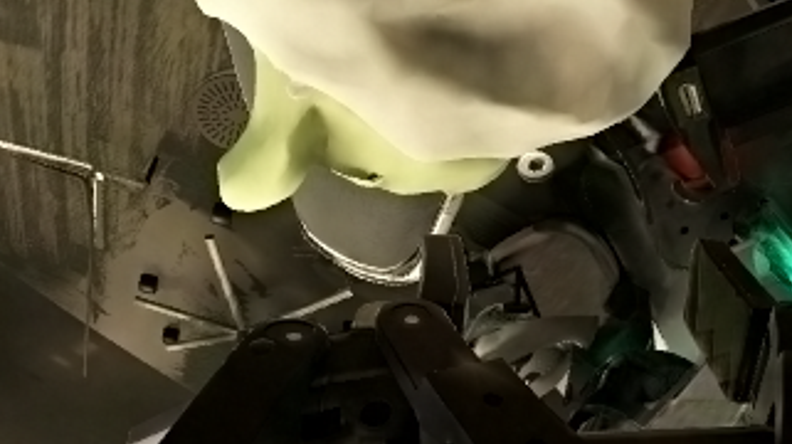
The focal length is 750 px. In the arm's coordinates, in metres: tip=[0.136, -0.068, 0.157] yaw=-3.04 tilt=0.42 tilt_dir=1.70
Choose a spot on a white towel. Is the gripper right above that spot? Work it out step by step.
White towel: pixel (358, 13)
Spot straight below the gripper: (536, 55)
Offset right in the image ~ -0.055 m
Offset up in the image ~ 0.019 m
Image right, in the arm's axes = (cos(yaw), sin(yaw)) = (cos(-3.04), sin(-3.04)) = (-0.995, -0.101)
Image up, in the arm's axes = (-sin(yaw), cos(yaw)) = (0.101, -0.995)
Move = offset right * image right + offset up * image up = -0.055 * (-0.995, -0.101) + 0.019 * (0.101, -0.995) = (0.057, -0.013) m
New position = tip + move = (0.136, -0.068) + (0.057, -0.013) = (0.193, -0.081) m
Distance to move = sqrt(0.057**2 + (-0.013)**2) = 0.058 m
Lined up (within 0.02 m)? 0.058 >= 0.02, so no
